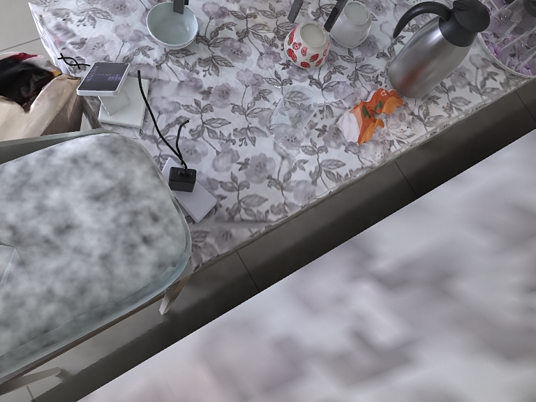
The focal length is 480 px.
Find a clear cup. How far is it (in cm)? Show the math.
Location: (292, 122)
Opposite edges: (274, 110), (316, 110)
Span in the image = 316 − 274 = 42 px
Real span ≈ 9.7 cm
Depth = focal length × real span / span in the image = 480 × 9.7 / 42 = 110.9 cm
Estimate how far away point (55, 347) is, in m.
0.544
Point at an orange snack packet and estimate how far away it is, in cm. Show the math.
Location: (354, 122)
Opposite edges: (346, 111), (371, 138)
Span in the image = √((371 − 346)² + (138 − 111)²) = 37 px
Real span ≈ 9.2 cm
Depth = focal length × real span / span in the image = 480 × 9.2 / 37 = 119.4 cm
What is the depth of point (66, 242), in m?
0.523
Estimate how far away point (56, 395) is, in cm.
151.3
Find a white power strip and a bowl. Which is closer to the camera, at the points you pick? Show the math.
White power strip: pixel (193, 204), depth ≈ 99.9 cm
Bowl: pixel (172, 23), depth ≈ 112.5 cm
Depths: 99.9 < 112.5
Answer: white power strip
